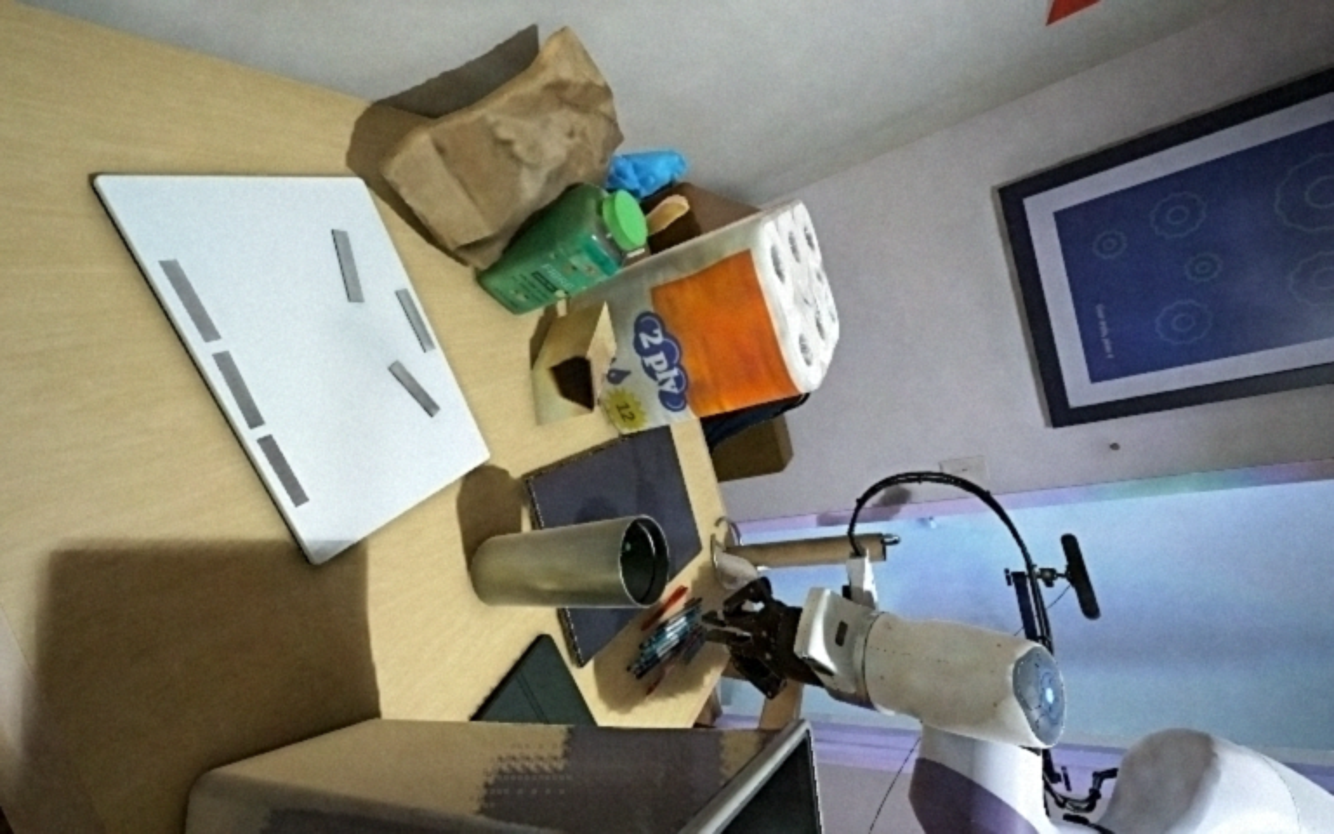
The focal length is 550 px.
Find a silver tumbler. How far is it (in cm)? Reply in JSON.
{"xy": [535, 569], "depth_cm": 50.0}
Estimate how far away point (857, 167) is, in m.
1.494
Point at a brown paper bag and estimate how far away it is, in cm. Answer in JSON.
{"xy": [506, 190], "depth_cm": 56.6}
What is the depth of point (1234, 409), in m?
1.266
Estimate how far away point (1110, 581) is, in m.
1.822
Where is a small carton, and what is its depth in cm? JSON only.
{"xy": [574, 369], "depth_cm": 64.4}
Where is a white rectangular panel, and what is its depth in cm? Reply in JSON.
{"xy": [344, 376], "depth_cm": 46.7}
